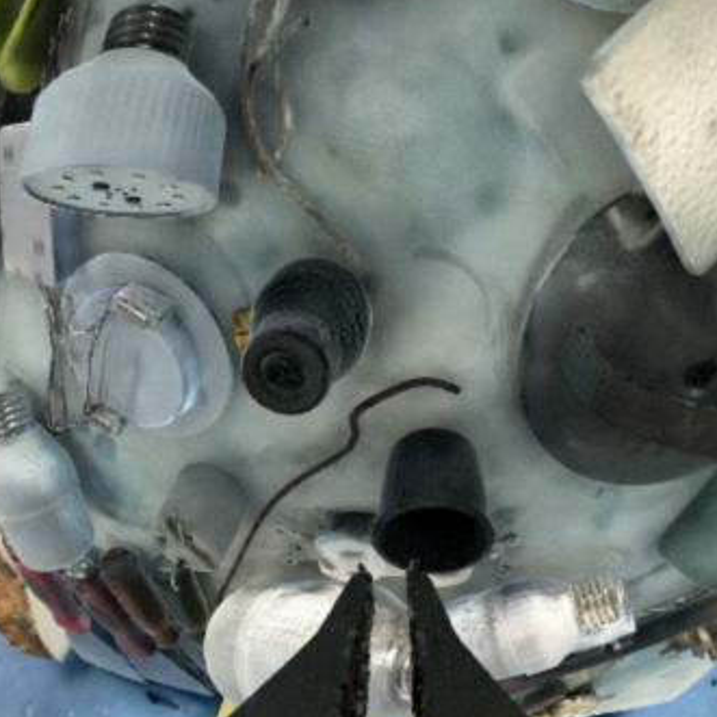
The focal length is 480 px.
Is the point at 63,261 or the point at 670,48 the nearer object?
the point at 670,48

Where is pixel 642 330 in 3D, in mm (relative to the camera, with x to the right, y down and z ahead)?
(88, -8, 129)

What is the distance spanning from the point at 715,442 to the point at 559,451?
2.63 inches

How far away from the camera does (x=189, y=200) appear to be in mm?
119

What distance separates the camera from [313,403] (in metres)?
0.124

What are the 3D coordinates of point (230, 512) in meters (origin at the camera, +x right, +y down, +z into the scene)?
(-0.053, 0.063, 0.186)

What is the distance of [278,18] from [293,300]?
74 mm

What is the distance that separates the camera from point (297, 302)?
0.423 feet

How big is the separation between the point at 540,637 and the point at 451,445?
0.103 metres

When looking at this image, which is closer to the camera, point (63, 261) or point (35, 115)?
point (35, 115)

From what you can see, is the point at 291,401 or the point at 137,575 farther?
the point at 137,575

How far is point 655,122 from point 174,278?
14.7cm

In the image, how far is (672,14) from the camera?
0.203ft

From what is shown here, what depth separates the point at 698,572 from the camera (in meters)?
0.161

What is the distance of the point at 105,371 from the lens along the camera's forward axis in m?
0.163

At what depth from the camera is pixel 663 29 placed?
0.064 meters

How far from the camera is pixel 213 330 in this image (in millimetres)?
159
